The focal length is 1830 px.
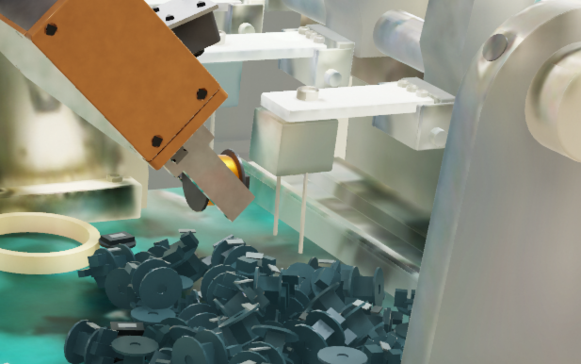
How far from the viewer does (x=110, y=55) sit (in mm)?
725

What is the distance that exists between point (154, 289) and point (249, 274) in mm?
71

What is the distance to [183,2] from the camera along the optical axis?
2.713 feet

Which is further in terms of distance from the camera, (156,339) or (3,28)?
(156,339)

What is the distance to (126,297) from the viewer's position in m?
1.309

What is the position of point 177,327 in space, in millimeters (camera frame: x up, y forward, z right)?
(-94, 1182, -73)

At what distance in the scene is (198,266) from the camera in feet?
4.378

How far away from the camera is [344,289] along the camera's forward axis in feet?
4.207

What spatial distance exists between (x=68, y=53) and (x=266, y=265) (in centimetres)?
58.0

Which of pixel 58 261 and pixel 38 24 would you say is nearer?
pixel 38 24

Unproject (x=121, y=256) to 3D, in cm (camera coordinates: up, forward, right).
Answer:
(-5.5, 134.9, -12.4)

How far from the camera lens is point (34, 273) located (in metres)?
1.364

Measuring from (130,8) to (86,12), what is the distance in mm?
19

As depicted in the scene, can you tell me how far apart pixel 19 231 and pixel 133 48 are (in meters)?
0.742

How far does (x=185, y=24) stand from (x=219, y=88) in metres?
0.070

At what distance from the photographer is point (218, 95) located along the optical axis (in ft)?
2.475

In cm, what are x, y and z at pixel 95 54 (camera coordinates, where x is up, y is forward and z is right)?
(5.0, 72.2, -7.7)

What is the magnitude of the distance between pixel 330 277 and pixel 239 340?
0.124 m

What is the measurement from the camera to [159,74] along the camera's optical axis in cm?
73.8

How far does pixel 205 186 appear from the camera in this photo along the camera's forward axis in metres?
0.830

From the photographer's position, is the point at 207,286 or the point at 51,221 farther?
the point at 51,221

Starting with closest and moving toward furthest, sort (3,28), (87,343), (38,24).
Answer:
1. (38,24)
2. (3,28)
3. (87,343)

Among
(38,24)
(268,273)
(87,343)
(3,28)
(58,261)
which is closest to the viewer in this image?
(38,24)
